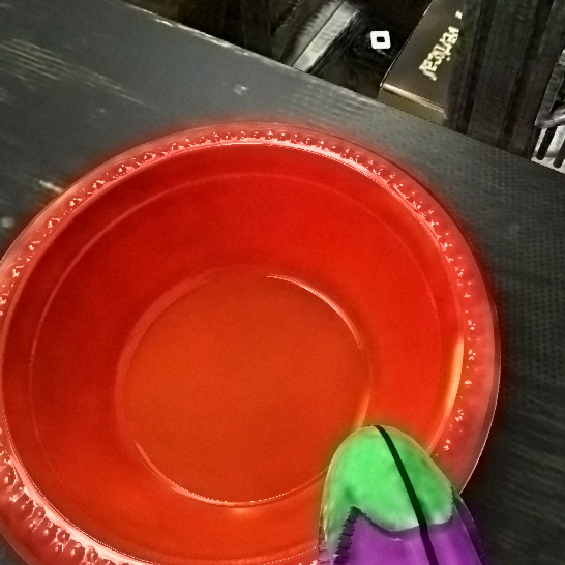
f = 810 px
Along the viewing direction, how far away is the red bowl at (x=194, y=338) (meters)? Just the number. 0.331
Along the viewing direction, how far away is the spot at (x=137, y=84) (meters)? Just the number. 0.396
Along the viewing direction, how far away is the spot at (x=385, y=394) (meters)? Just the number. 0.308
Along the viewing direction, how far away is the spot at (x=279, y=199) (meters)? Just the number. 0.323
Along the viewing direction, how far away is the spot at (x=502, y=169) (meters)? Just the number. 0.363
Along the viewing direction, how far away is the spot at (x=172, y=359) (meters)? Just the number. 0.328
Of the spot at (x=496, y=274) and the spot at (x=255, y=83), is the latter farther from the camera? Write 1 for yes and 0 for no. 1
